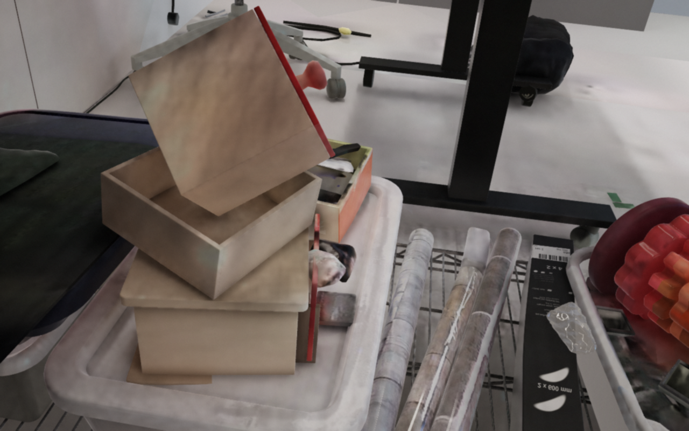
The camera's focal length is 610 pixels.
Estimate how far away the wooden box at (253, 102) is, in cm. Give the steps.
True size ≈ 14.9 cm
Edges: (161, 151), (321, 67)
Size in pixels = sqrt((321 - 161)^2 + (151 - 67)^2) = 181 px
Distance = focal length * true size / size in pixels = 610 * 14.9 / 181 = 50.2 cm
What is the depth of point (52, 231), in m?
0.568
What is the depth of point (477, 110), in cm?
117.2
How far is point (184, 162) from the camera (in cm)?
47.6
